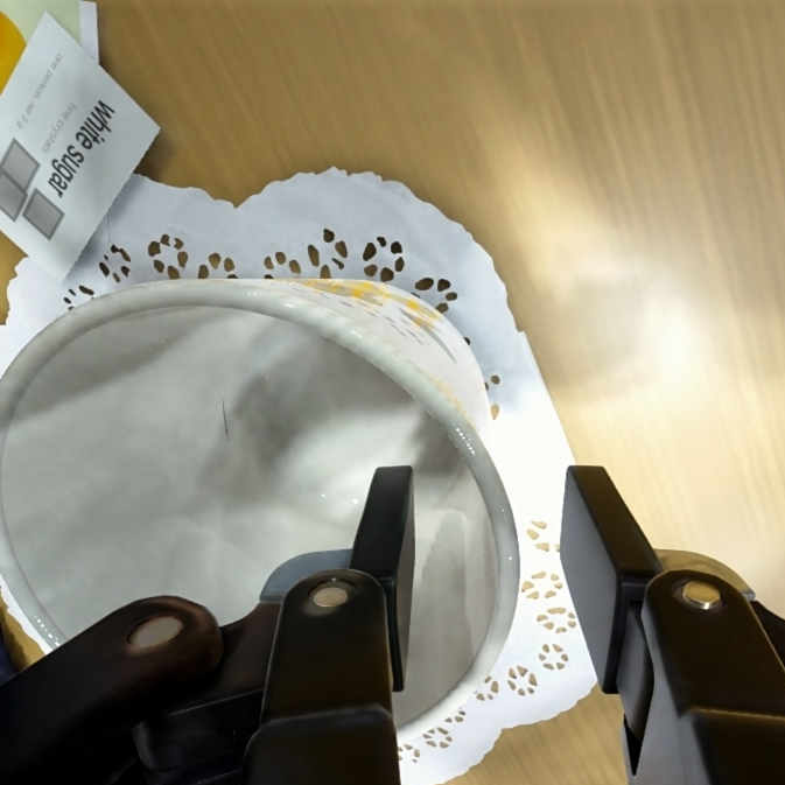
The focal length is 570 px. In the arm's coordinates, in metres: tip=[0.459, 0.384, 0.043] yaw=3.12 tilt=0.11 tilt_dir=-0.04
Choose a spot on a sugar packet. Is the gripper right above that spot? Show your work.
Sugar packet: pixel (55, 156)
Where the gripper would land: (493, 443)
Offset right in the image ≈ -0.122 m
Offset up in the image ≈ 0.069 m
Image right, in the arm's axes = (cos(yaw), sin(yaw)) = (cos(3.12), sin(3.12)) = (-1.000, 0.022)
Image up, in the arm's axes = (-sin(yaw), cos(yaw)) = (-0.022, -1.000)
Move = offset right × image right + offset up × image up = -0.122 × (-1.000, 0.022) + 0.069 × (-0.022, -1.000) = (0.120, -0.072) m
New position = tip + move = (0.459, 0.384) + (0.120, -0.072) = (0.579, 0.312) m
Distance to move = √(0.120² + (-0.072)²) = 0.140 m
Lined up (within 0.02 m)? 0.140 ≥ 0.02, so no
